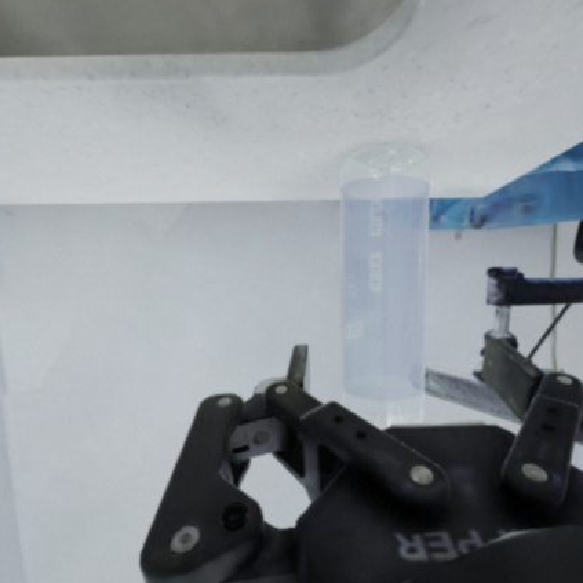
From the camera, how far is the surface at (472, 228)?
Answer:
Roughly 33.7 inches
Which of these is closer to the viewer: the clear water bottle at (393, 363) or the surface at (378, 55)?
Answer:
The surface at (378, 55)
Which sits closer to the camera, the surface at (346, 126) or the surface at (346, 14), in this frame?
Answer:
The surface at (346, 14)
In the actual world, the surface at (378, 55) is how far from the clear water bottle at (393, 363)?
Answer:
Roughly 7.3 inches
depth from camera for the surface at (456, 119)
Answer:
Roughly 8.0 inches
